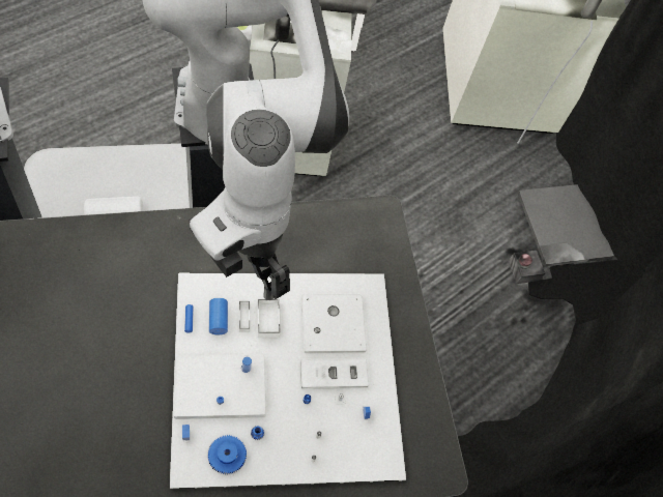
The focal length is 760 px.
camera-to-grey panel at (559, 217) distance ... 2.47 m
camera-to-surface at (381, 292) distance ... 1.42 m
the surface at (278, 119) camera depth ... 0.88 m
